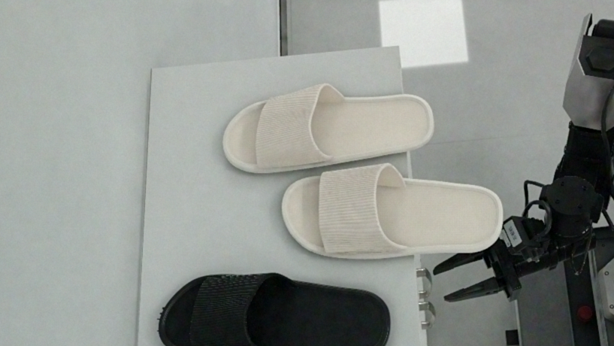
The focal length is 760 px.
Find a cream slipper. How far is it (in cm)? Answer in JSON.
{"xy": [424, 207], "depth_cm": 87.5}
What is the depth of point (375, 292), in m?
0.86
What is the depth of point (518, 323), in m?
1.55
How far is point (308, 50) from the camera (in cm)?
203.1
